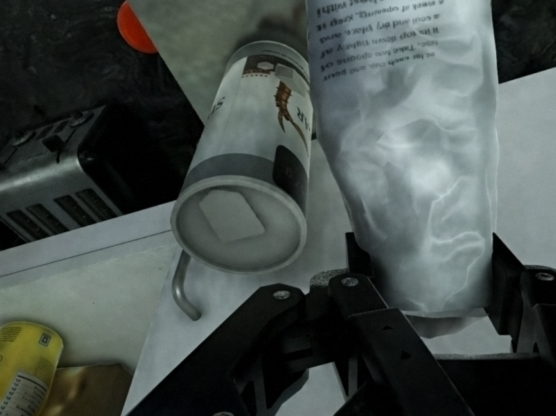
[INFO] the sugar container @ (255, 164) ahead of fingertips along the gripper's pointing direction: 8.6 cm
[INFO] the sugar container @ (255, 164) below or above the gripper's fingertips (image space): Above
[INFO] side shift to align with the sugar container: 7.4 cm to the left
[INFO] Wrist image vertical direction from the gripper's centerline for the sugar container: Up
